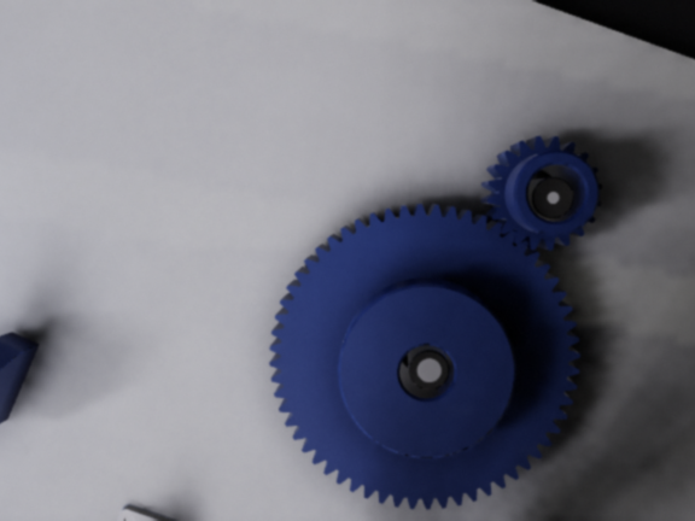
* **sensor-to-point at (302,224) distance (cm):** 14.9
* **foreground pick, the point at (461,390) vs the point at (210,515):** point at (461,390)
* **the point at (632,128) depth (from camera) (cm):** 14.3
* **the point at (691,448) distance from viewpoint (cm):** 14.8
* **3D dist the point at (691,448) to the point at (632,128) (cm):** 7.0
